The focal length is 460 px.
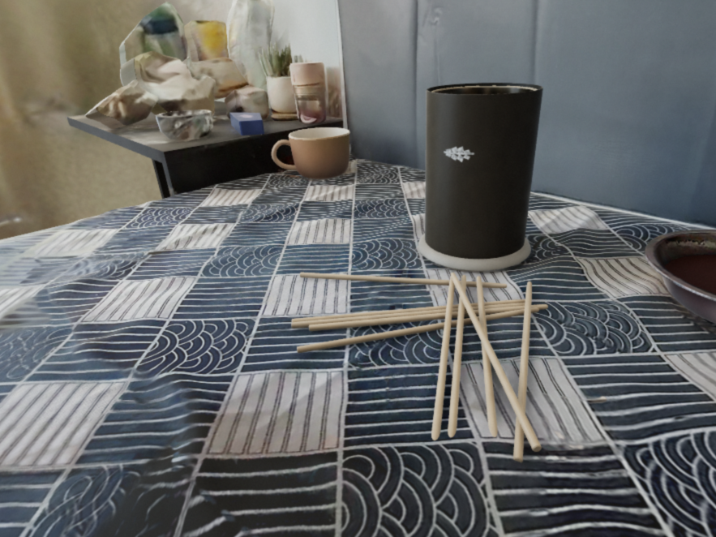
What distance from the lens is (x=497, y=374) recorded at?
29.8 centimetres

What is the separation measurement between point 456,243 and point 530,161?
0.10 metres

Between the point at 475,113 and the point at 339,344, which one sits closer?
the point at 339,344

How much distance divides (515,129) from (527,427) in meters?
0.26

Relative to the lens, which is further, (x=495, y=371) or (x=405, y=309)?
(x=405, y=309)

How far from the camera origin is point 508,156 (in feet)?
1.34

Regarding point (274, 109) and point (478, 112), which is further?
point (274, 109)

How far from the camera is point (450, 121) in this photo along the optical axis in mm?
409

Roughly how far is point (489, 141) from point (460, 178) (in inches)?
1.62

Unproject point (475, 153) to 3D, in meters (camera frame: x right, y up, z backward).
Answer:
(0.106, 0.103, -0.408)

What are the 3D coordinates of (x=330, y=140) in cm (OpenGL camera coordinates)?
(-4.2, 20.5, -74.5)

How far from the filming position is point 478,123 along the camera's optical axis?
0.40 m

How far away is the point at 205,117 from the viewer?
80.9cm

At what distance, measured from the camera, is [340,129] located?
2.676 feet

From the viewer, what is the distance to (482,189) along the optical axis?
421mm

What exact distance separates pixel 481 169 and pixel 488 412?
0.746 feet

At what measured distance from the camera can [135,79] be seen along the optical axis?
3.112ft
